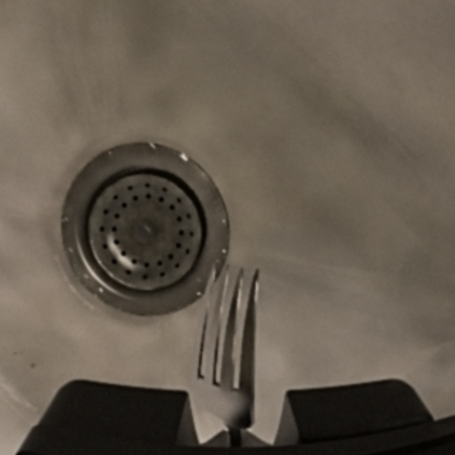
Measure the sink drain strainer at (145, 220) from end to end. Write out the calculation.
Physical size: about 7.9 cm
Opposite edges: (145, 174), (145, 290)
Size in pixels = 290 - 174 = 116 px
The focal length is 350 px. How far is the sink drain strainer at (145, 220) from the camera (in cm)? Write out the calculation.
Distance from the camera = focal length * physical size / size in pixels = 350 * 7.9 / 116 = 23.8 cm
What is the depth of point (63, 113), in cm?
20.0
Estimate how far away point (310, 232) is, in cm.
20.9
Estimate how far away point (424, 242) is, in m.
0.21
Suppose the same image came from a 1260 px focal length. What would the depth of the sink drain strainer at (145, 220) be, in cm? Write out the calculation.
Distance from the camera = focal length * physical size / size in pixels = 1260 * 7.9 / 116 = 85.8 cm
